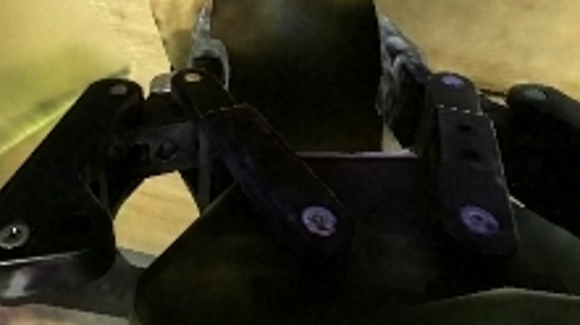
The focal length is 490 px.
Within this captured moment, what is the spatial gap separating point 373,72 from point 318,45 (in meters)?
0.02

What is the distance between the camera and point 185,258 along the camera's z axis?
0.263ft

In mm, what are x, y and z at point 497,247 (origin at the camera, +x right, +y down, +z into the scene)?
(30, 12, 83)

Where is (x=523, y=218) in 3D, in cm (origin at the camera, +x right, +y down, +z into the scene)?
(4.0, 0.9, 9.9)

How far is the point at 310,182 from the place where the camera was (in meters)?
0.09

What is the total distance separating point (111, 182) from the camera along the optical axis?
12.1 cm

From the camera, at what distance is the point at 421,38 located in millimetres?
502

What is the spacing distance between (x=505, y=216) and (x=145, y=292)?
58 millimetres

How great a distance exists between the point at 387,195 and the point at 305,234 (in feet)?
0.08

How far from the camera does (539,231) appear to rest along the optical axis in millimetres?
96

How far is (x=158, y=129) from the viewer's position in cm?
11.3

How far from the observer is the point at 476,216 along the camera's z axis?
88 millimetres

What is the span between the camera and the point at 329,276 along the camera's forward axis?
8.1 cm

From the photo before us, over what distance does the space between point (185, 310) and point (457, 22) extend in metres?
0.48

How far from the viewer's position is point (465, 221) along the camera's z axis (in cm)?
8.6

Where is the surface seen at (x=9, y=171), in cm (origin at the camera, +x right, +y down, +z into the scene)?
(-42.3, 1.5, 69.2)
